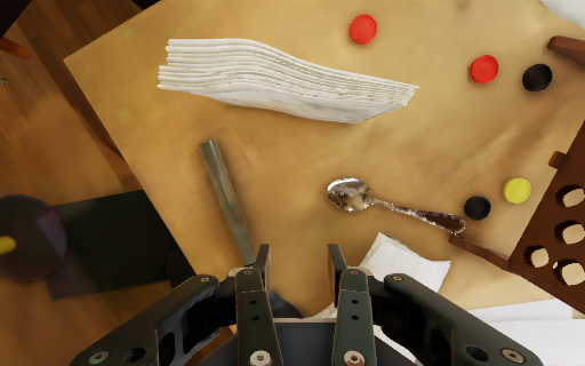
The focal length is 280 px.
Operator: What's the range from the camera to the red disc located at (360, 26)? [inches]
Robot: Approximately 12.9 inches
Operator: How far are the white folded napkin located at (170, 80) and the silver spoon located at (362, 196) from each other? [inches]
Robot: Approximately 10.2 inches
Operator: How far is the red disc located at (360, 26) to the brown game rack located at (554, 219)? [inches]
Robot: Approximately 11.6 inches
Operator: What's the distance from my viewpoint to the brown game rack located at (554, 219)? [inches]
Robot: Approximately 11.5 inches
